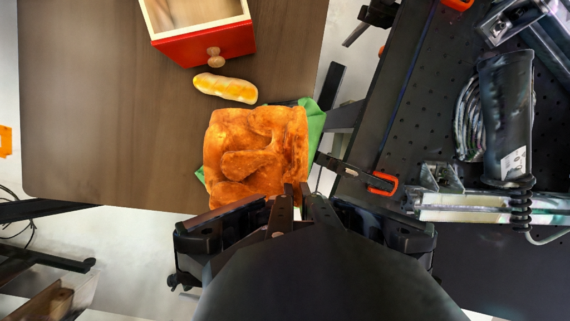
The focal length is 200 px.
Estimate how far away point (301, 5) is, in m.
0.32
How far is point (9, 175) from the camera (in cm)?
96.2
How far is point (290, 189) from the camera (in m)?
0.16
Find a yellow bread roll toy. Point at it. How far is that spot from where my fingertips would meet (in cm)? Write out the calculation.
Where the fingertips would meet: pixel (295, 193), depth ~ 18.7 cm
Yellow bread roll toy: pixel (219, 82), depth ~ 30.4 cm
Forward = object depth - fingertip depth = 30.4 - 18.7 = 11.7 cm
Right of the fingertips ~ -10.9 cm
Down from the fingertips ~ -14.8 cm
Total distance = sqrt(forward**2 + right**2 + down**2) = sqrt(11.7**2 + (-10.9)**2 + (-14.8)**2) = 21.8 cm
